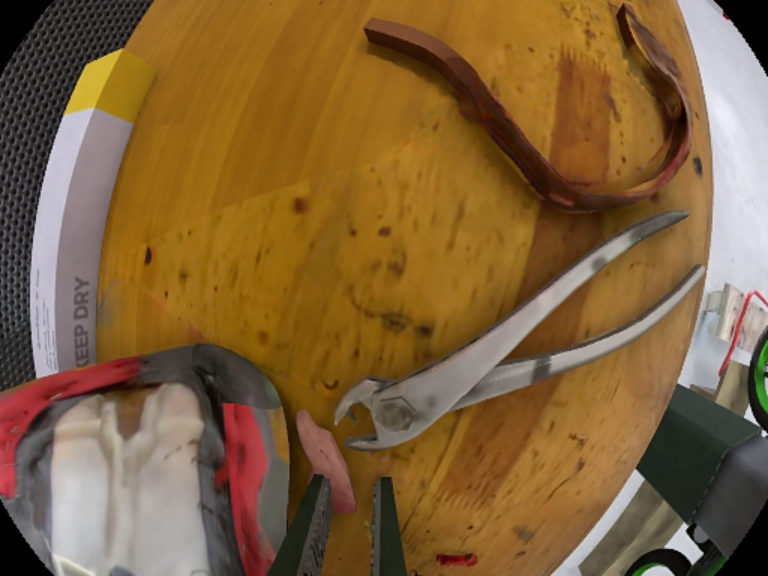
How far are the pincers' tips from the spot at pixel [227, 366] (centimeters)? 8.2 cm in a straight line.
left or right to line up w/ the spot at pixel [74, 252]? Left, as far as I can tell.
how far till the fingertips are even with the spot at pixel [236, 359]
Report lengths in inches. That'd be 0.4 in.
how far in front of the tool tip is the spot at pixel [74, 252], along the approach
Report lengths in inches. I'd say 0.2 in.
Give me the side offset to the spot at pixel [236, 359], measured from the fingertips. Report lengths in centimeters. 5.0 cm to the left.
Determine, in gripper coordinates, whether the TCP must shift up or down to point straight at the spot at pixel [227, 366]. It's up.
